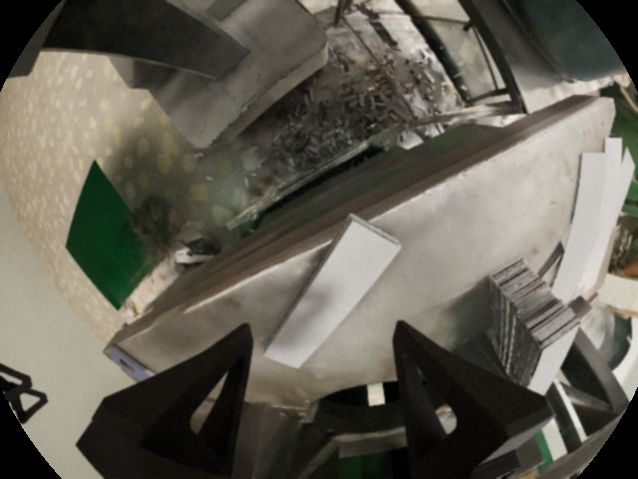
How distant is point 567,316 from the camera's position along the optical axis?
0.307 ft

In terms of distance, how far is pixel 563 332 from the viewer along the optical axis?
9.0 centimetres

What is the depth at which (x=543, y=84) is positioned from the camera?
0.648 ft

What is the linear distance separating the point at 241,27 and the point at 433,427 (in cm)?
80.5

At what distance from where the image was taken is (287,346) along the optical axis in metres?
0.193

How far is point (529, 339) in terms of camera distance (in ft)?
0.366

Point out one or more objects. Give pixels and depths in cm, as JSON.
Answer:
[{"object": "green floor mat", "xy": [134, 252], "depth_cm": 112.0}, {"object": "loose grey metal strips", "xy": [584, 285], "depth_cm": 16.9}]

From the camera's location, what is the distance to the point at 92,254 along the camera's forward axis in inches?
45.73

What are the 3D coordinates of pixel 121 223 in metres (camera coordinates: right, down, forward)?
(-1.105, -0.092, 1.034)

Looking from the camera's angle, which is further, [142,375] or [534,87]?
[142,375]

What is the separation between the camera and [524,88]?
0.687 feet

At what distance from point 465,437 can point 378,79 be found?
916mm

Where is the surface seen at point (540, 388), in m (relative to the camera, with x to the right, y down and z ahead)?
(0.207, 0.139, 0.126)

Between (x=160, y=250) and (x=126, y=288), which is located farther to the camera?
(x=126, y=288)

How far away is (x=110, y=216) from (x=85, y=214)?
28.9cm

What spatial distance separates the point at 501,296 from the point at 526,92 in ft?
1.009

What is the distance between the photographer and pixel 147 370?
0.902 ft

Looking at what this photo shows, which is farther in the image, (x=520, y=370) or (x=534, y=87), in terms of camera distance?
(x=534, y=87)
